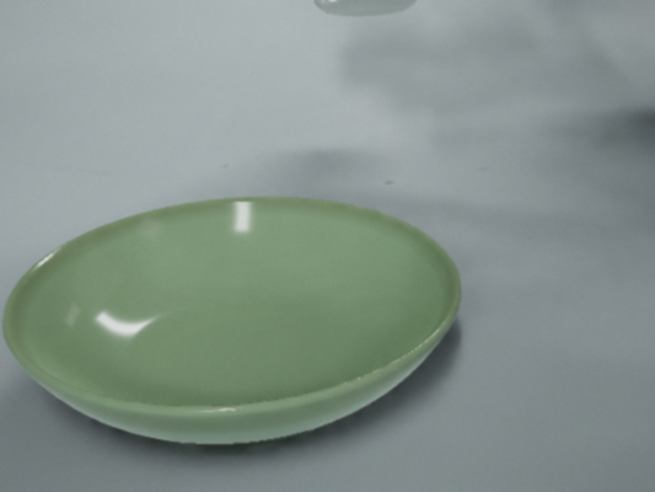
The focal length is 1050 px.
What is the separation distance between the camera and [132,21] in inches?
22.76

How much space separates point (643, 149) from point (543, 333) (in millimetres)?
136

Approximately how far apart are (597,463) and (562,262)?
0.090 m

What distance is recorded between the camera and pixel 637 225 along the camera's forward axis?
12.07 inches

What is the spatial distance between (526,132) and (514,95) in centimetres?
4.6

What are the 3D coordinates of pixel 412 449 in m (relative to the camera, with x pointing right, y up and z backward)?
(0.017, -0.041, -0.213)

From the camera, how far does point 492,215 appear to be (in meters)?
0.317

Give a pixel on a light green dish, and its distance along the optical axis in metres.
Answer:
(306,297), 0.262 metres

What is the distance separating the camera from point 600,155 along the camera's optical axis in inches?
14.16

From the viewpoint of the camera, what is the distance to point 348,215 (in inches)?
10.59

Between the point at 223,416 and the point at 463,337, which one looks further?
the point at 463,337

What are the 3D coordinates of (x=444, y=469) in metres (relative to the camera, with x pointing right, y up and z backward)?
(0.023, -0.044, -0.207)

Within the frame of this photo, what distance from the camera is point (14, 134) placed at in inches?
16.03

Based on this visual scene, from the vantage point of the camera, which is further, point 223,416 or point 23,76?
point 23,76

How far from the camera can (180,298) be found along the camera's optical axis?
0.861ft

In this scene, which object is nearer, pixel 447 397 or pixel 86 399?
pixel 86 399

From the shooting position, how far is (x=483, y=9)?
568mm
